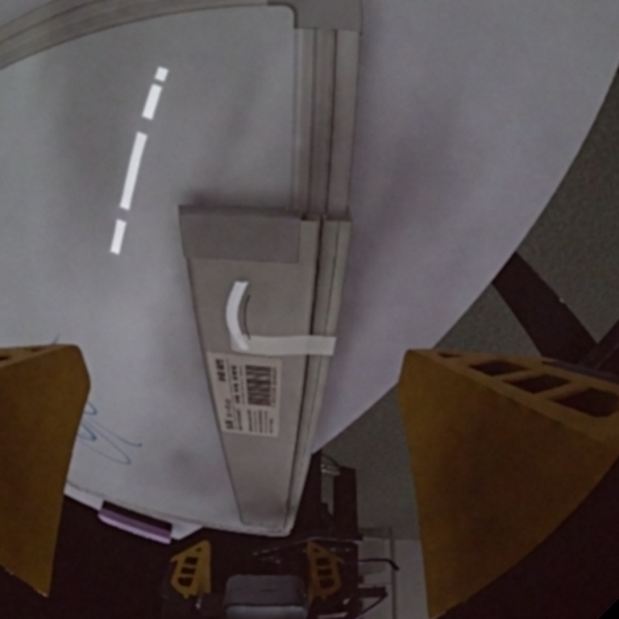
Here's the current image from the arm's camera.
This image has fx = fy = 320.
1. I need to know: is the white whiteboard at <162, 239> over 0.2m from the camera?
No
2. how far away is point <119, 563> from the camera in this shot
0.780m
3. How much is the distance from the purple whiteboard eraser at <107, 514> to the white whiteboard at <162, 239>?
0.461m
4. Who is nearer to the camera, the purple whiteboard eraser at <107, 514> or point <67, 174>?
Point <67, 174>
